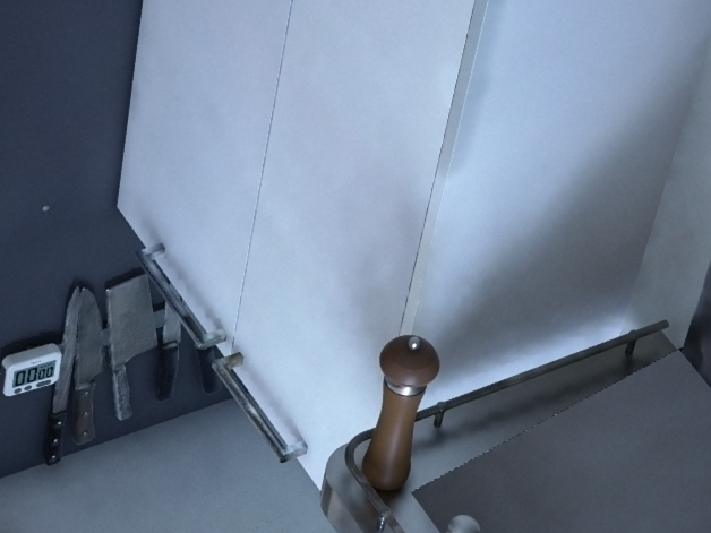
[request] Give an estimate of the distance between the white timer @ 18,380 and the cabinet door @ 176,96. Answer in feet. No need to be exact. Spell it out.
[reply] Two feet
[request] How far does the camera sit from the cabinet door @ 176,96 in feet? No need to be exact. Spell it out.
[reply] Thirteen feet
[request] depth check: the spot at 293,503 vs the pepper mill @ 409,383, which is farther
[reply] The spot at 293,503
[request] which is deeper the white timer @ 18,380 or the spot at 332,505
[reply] The white timer @ 18,380
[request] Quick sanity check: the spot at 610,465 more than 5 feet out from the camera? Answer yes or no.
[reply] Yes
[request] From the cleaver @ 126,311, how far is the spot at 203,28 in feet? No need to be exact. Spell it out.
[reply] Two feet
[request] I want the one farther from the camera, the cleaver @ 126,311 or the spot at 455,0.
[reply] The cleaver @ 126,311
